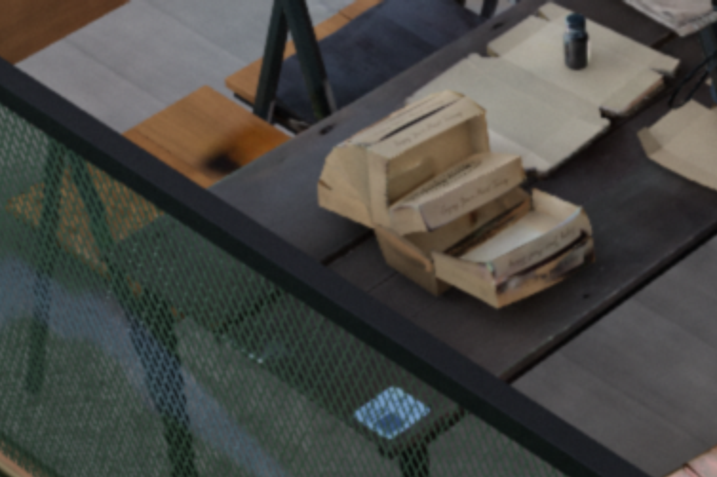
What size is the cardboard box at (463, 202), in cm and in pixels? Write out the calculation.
Physical size ≈ 20.7 cm
Edge pixels: (401, 241), (522, 167)
Size in the image = √((522 - 401)² + (241 - 167)²) = 142 px
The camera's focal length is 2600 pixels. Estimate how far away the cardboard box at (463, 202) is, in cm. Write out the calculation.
Depth = focal length · physical size / size in the image = 2600 · 20.7 / 142 = 379.0 cm
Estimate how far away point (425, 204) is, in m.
3.659
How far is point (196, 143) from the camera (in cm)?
436.9
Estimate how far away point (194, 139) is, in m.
4.375
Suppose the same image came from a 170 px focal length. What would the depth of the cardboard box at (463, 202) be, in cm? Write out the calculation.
Depth = focal length · physical size / size in the image = 170 · 20.7 / 142 = 24.8 cm
